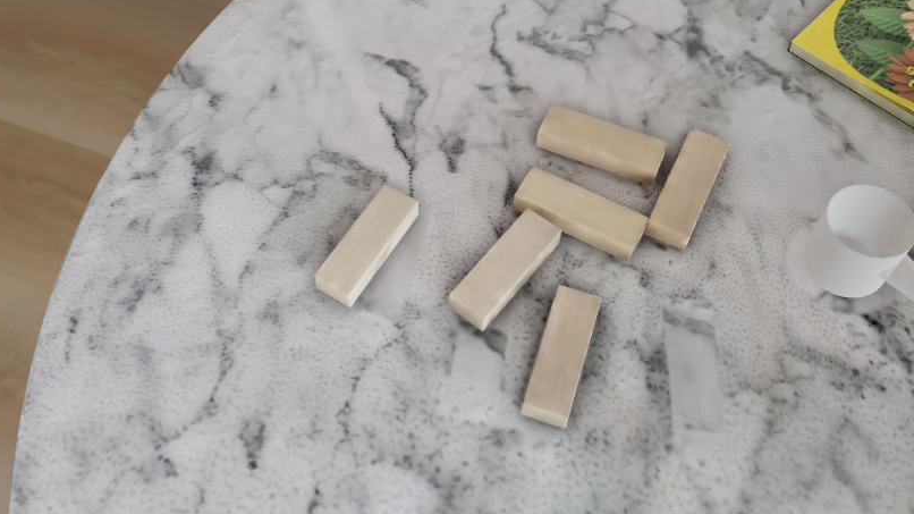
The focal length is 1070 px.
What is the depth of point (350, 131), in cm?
69.5
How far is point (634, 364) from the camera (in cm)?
59.0
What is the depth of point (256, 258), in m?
0.646
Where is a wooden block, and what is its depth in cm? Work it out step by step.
Location: (699, 182)
Edge pixels: (666, 179), (707, 196)
Size in pixels = sqrt((707 - 666)^2 + (196 - 179)^2) = 44 px
True size ≈ 2.5 cm
Depth = focal length * true size / size in pixels = 1070 * 2.5 / 44 = 60.8 cm
